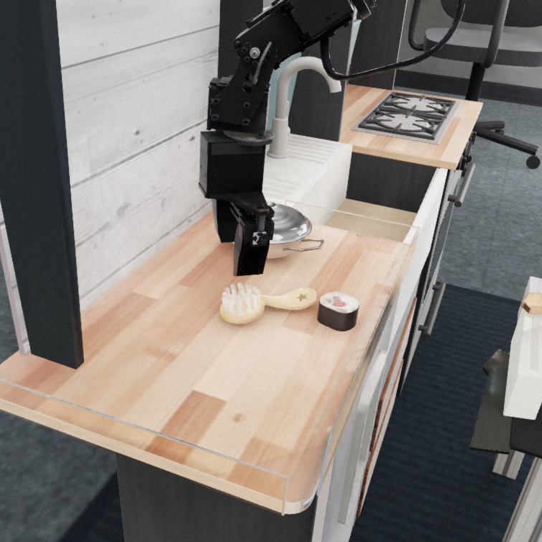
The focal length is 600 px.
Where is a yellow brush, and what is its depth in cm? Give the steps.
Pixel: (240, 308)
Opposite edges: (223, 302), (313, 302)
Size in the image = 313 - 223 = 90 px
Actual size ~ 8.5 cm
Distance from the camera = focal length * actual size / size in the image = 600 * 8.5 / 90 = 56.7 cm
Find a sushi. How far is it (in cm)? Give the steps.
Pixel: (332, 305)
Opposite edges: (318, 307), (357, 314)
Size in the image = sqrt((357 - 318)**2 + (314 - 307)**2) = 40 px
Actual size ~ 3.5 cm
Distance from the camera = focal length * actual size / size in the image = 600 * 3.5 / 40 = 52.5 cm
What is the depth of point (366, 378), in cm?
56.4
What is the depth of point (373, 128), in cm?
103.2
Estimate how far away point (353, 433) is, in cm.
56.8
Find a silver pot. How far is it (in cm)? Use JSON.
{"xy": [272, 250], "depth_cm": 60.8}
